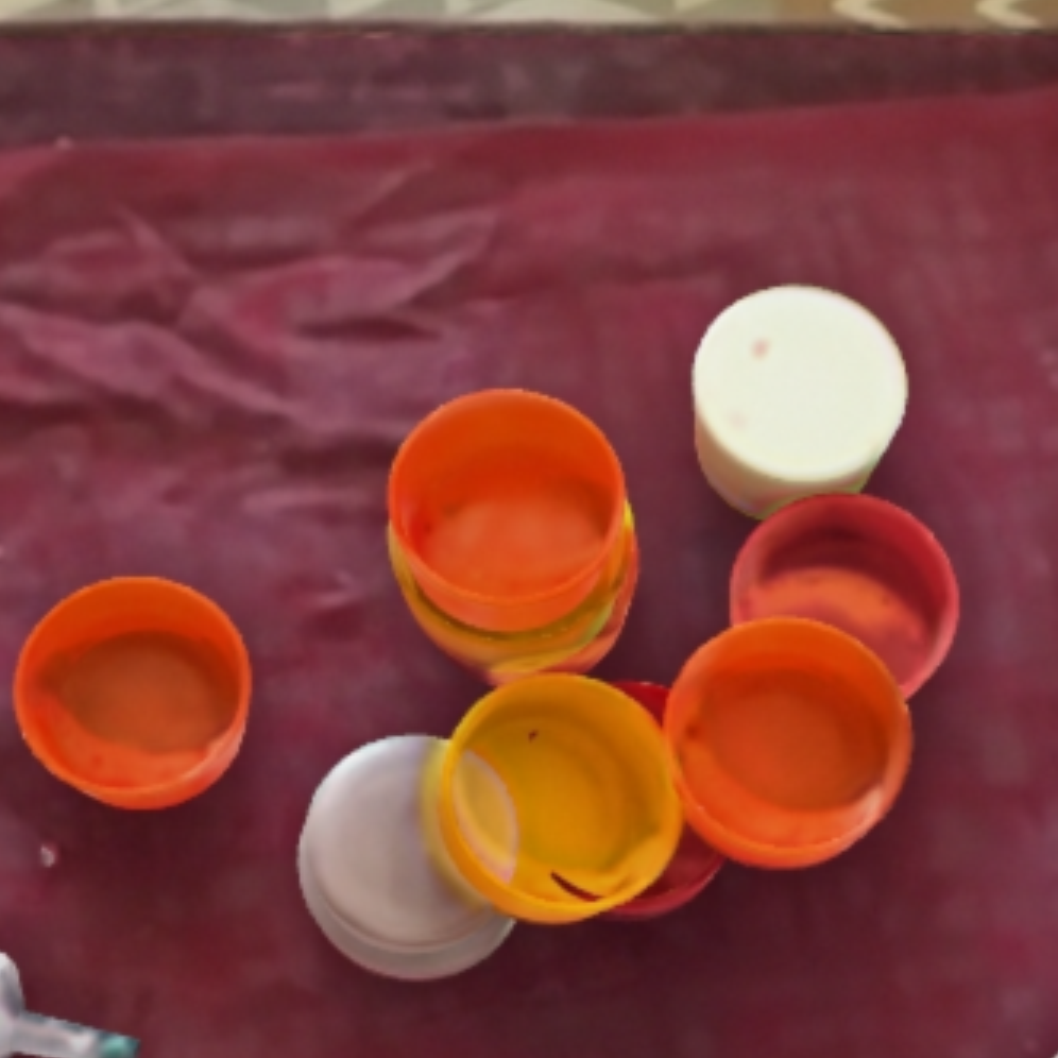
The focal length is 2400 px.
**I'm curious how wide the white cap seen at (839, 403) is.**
2.9 cm

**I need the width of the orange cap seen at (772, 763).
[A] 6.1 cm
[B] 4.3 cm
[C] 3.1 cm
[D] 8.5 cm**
C

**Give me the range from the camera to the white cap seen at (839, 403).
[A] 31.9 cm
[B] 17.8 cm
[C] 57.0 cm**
A

